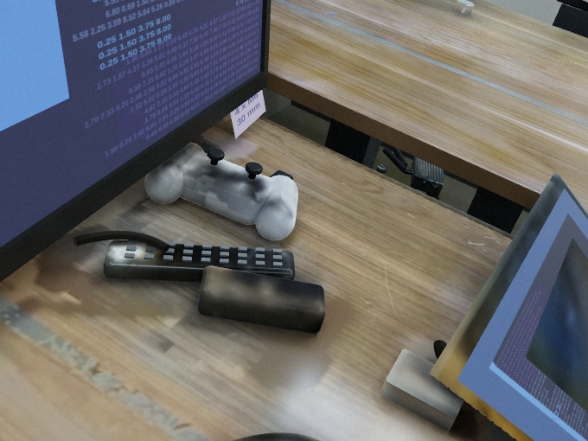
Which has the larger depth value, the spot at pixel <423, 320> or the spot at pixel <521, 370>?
spot at pixel <423, 320>
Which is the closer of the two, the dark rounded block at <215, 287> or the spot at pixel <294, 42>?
dark rounded block at <215, 287>
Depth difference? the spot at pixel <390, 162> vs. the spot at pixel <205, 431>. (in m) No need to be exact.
2.01
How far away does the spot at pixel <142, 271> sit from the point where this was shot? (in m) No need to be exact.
0.53
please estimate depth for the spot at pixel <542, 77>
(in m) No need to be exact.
1.01
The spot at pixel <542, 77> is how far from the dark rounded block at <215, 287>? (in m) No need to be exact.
0.75
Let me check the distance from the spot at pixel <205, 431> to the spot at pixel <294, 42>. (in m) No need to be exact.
0.63
